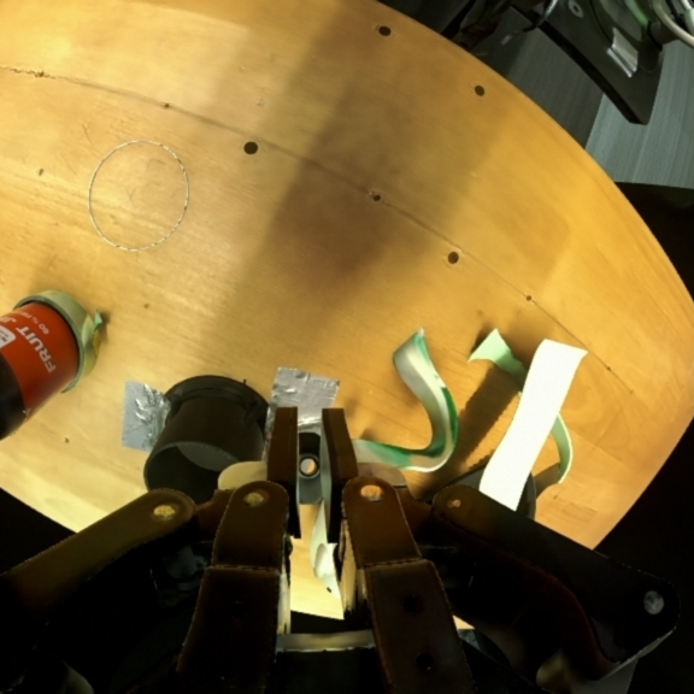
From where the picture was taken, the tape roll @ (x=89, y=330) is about 24.5 centimeters away.
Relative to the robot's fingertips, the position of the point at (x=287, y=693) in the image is lower.
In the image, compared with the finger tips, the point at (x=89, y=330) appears higher.
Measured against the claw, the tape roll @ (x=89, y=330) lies left.
